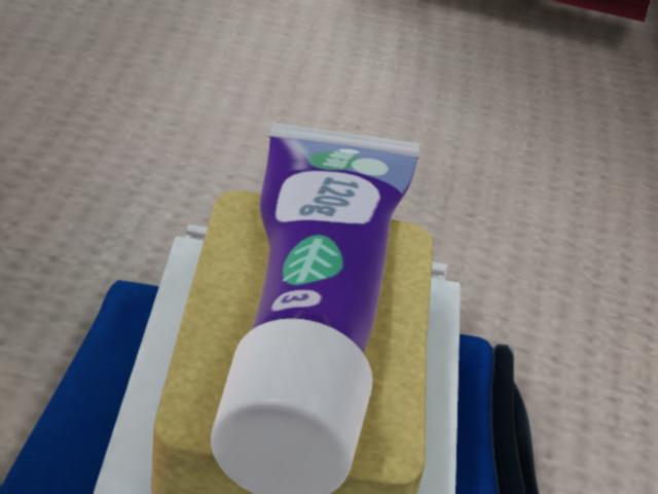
The depth at the purple toothpaste tube at (314, 256) is 317 millimeters.
Compared with pixel (142, 487), pixel (418, 72) is farther from the lens by 274 millimeters.
The range from the camera to pixel (97, 372) is 383 millimeters.
Pixel (643, 377) has a depth from the camera of 444 millimeters.
Pixel (476, 68) is at a depth of 598 millimeters.
From the viewpoint of this photo, pixel (388, 107) is 560 millimeters away.
Pixel (418, 65) is at a depth of 593 millimeters.
